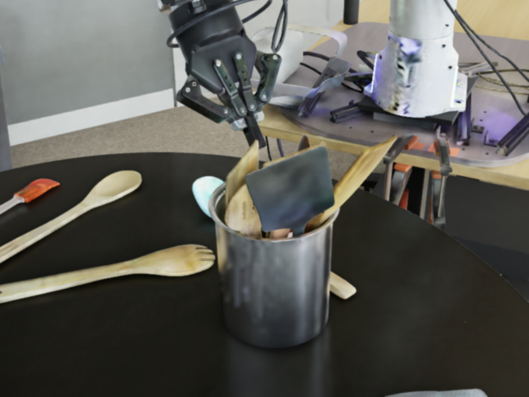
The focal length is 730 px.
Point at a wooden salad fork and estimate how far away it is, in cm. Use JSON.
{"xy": [172, 265], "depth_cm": 97.0}
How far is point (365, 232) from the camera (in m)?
1.030
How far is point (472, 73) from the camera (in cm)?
148.6
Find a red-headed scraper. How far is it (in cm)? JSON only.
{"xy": [43, 187], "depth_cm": 116.2}
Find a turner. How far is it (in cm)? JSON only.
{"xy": [281, 196], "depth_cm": 68.9}
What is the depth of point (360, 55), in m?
1.452
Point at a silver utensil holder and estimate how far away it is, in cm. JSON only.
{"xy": [292, 270], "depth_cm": 78.2}
